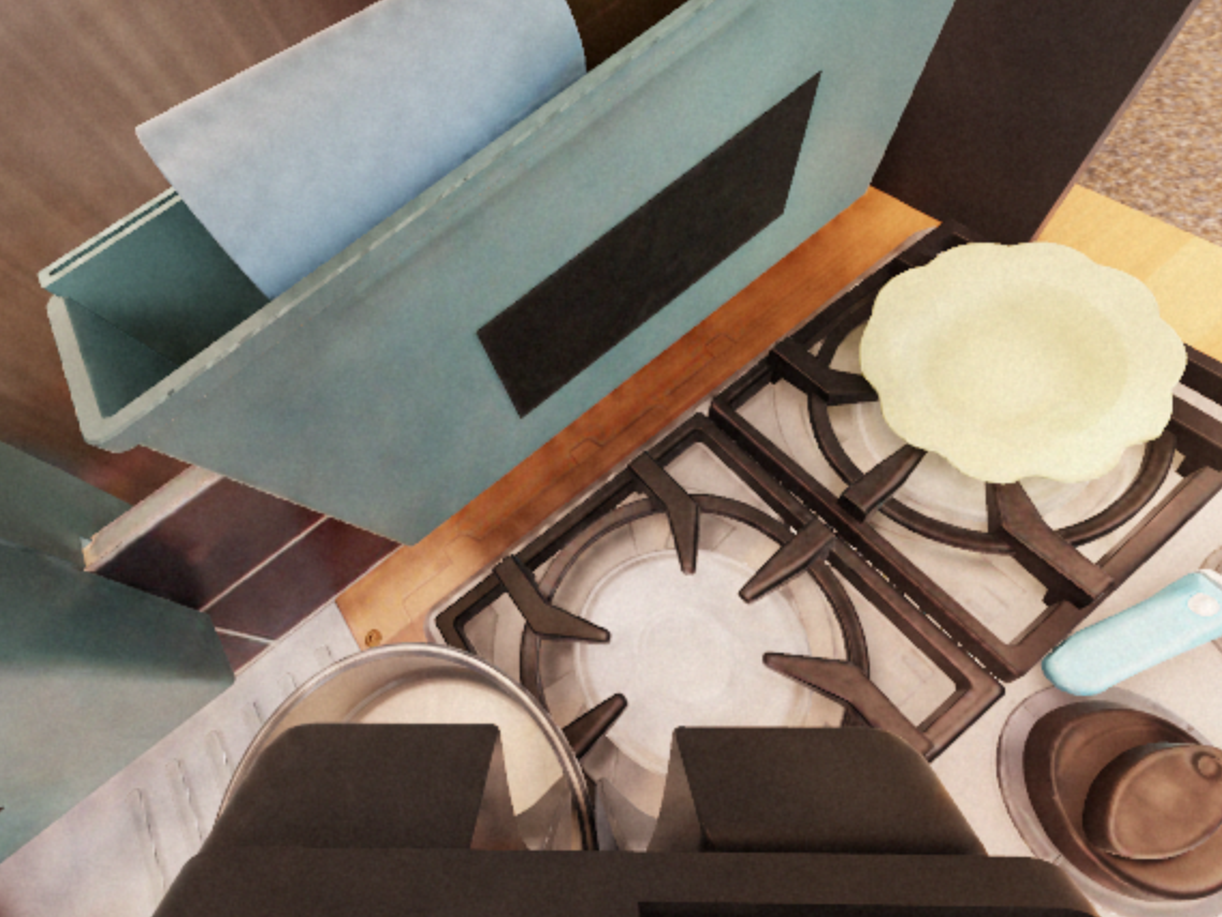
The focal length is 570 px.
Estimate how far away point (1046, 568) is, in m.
0.174
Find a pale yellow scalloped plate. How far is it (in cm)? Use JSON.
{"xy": [1102, 374], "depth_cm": 18.7}
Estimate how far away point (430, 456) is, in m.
0.163
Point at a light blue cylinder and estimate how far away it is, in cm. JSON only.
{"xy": [301, 147], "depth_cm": 9.0}
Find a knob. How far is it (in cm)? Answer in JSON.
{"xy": [1128, 780], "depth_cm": 14.5}
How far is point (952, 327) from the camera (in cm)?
21.1
